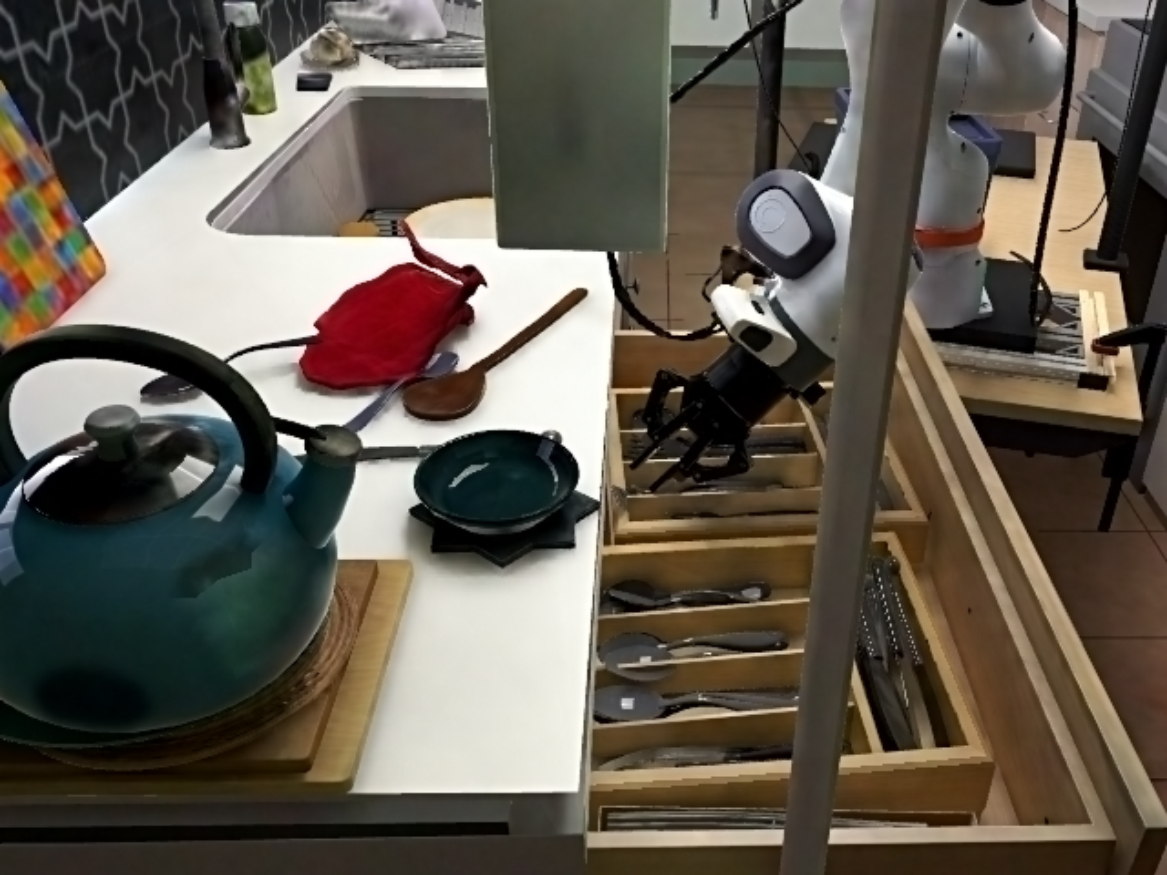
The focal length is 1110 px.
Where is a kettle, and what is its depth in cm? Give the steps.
Pixel: (179, 458)
Edges: (32, 464), (218, 464)
Size in the image = 218 − 32 = 186 px
Real size ≈ 9.9 cm
Distance = focal length × real size / size in the image = 1110 × 9.9 / 186 = 59.1 cm
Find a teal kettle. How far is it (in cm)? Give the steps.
Pixel: (206, 597)
Edges: (181, 341), (181, 723)
Size in the image = 723 − 341 = 382 px
Real size ≈ 20.4 cm
Distance = focal length × real size / size in the image = 1110 × 20.4 / 382 = 59.3 cm
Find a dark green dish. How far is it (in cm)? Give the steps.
Pixel: (516, 498)
Edges: (414, 482), (578, 482)
Size in the image = 578 − 414 = 164 px
Real size ≈ 12.3 cm
Distance = focal length × real size / size in the image = 1110 × 12.3 / 164 = 83.2 cm
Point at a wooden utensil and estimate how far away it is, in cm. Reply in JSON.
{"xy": [460, 387], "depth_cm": 102.3}
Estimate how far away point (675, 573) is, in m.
1.078
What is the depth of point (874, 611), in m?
1.020
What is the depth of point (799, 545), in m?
1.076
